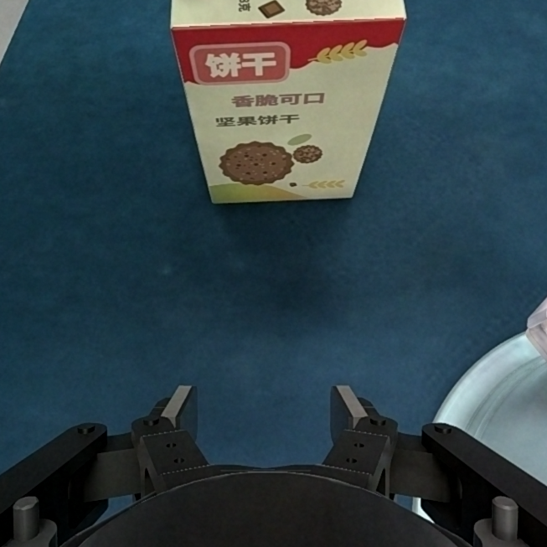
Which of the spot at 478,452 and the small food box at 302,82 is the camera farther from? Probably the small food box at 302,82.
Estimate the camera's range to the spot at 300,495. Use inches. Close to 2.3 inches.
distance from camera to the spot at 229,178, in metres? 0.303 metres or so.
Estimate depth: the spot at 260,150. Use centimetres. Its depth is about 27.6 centimetres.
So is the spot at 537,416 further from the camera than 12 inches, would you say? no
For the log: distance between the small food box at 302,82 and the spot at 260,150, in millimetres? Somewhere around 58 millimetres.
